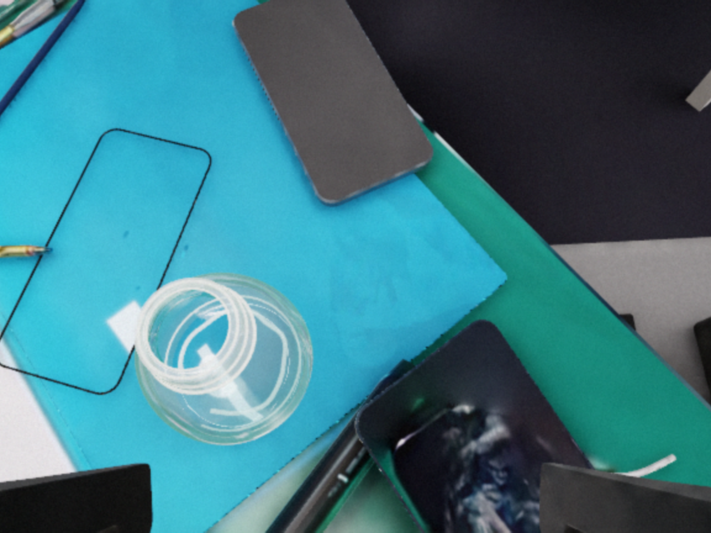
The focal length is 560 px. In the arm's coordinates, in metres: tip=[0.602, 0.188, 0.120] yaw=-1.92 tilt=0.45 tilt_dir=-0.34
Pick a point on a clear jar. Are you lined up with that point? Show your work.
Clear jar: pixel (198, 368)
Going straight down, the gripper lands at: (361, 476)
Gap right in the image ≈ -0.058 m
Gap up in the image ≈ 0.040 m
Image right, in the arm's axes = (cos(yaw), sin(yaw)) = (cos(-1.92), sin(-1.92)) = (-0.342, -0.940)
Image up, in the arm's axes = (-sin(yaw), cos(yaw)) = (0.940, -0.342)
Move = gap right * image right + gap up * image up = -0.058 * (-0.342, -0.940) + 0.040 * (0.940, -0.342) = (0.057, 0.041) m
Target = tip + move = (0.602, 0.188) + (0.057, 0.041) = (0.659, 0.229) m
Distance to move = sqrt(0.057^2 + 0.041^2) = 0.070 m
Lined up (within 0.02 m)? 0.070 >= 0.02, so no
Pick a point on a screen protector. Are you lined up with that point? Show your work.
Screen protector: pixel (87, 262)
Going straight down, the gripper lands at: (361, 476)
Gap right in the image ≈ -0.151 m
Gap up in the image ≈ 0.112 m
Image right, in the arm's axes = (cos(yaw), sin(yaw)) = (cos(-1.92), sin(-1.92)) = (-0.342, -0.940)
Image up, in the arm's axes = (-sin(yaw), cos(yaw)) = (0.940, -0.342)
Move = gap right * image right + gap up * image up = -0.151 * (-0.342, -0.940) + 0.112 * (0.940, -0.342) = (0.157, 0.104) m
Target = tip + move = (0.602, 0.188) + (0.157, 0.104) = (0.759, 0.292) m
Distance to move = sqrt(0.157^2 + 0.104^2) = 0.188 m
Lined up (within 0.02 m)? 0.188 >= 0.02, so no
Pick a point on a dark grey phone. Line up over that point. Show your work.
Dark grey phone: pixel (336, 141)
Going straight down, the gripper lands at: (361, 476)
Gap right in the image ≈ -0.015 m
Gap up in the image ≈ 0.183 m
Image right, in the arm's axes = (cos(yaw), sin(yaw)) = (cos(-1.92), sin(-1.92)) = (-0.342, -0.940)
Image up, in the arm's axes = (-sin(yaw), cos(yaw)) = (0.940, -0.342)
Move = gap right * image right + gap up * image up = -0.015 * (-0.342, -0.940) + 0.183 * (0.940, -0.342) = (0.177, -0.048) m
Target = tip + move = (0.602, 0.188) + (0.177, -0.048) = (0.779, 0.140) m
Distance to move = sqrt(0.177^2 + (-0.048)^2) = 0.183 m
Lined up before the move (within 0.02 m)? 0.183 >= 0.02, so no
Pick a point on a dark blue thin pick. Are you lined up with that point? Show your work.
Dark blue thin pick: pixel (52, 41)
Going straight down, the gripper lands at: (361, 476)
Gap right in the image ≈ -0.198 m
Gap up in the image ≈ 0.262 m
Image right, in the arm's axes = (cos(yaw), sin(yaw)) = (cos(-1.92), sin(-1.92)) = (-0.342, -0.940)
Image up, in the arm's axes = (-sin(yaw), cos(yaw)) = (0.940, -0.342)
Move = gap right * image right + gap up * image up = -0.198 * (-0.342, -0.940) + 0.262 * (0.940, -0.342) = (0.314, 0.097) m
Target = tip + move = (0.602, 0.188) + (0.314, 0.097) = (0.916, 0.285) m
Distance to move = sqrt(0.314^2 + 0.097^2) = 0.329 m
Lined up (within 0.02 m)? 0.329 >= 0.02, so no
